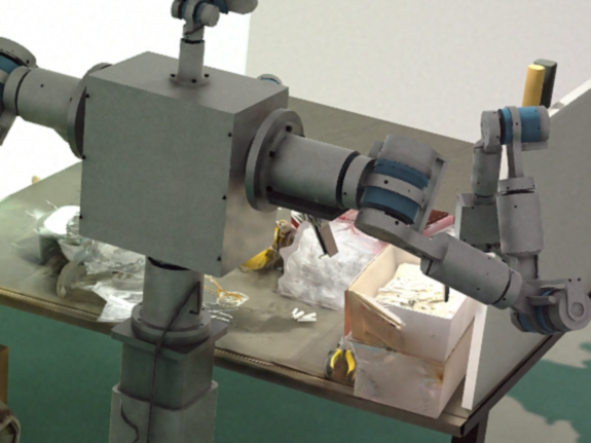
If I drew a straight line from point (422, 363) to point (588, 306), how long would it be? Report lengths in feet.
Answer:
1.6 ft.
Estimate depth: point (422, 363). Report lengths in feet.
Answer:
10.6 ft.
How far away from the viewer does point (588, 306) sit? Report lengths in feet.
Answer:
9.3 ft.
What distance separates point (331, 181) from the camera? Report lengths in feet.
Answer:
9.0 ft.
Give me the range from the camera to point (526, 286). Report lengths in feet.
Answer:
9.4 ft.
